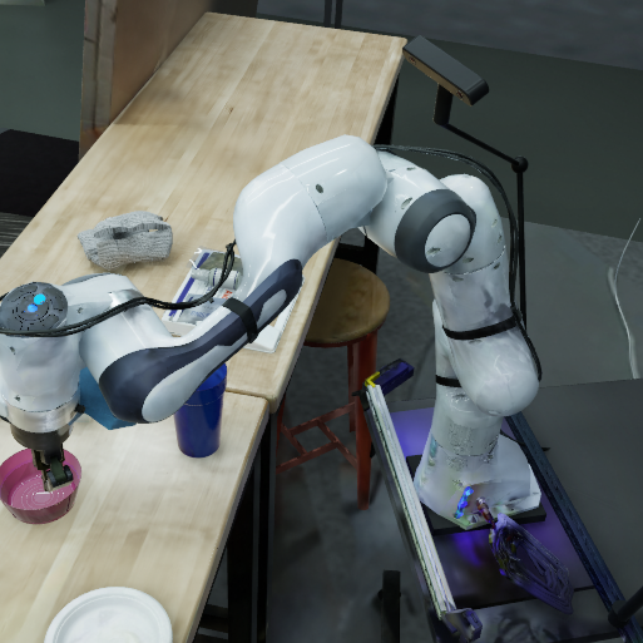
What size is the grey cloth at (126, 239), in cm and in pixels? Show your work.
Physical size ~ 17.1 cm
Edges: (84, 248), (171, 231)
Apparent size = sqrt((171 - 84)**2 + (248 - 231)**2) = 89 px
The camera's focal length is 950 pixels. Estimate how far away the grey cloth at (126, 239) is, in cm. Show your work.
Distance = focal length * physical size / apparent size = 950 * 17.1 / 89 = 182.5 cm
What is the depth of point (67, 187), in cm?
198.1
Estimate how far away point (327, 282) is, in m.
2.304
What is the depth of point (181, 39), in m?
2.575
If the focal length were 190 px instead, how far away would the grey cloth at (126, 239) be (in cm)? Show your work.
Distance = focal length * physical size / apparent size = 190 * 17.1 / 89 = 36.5 cm
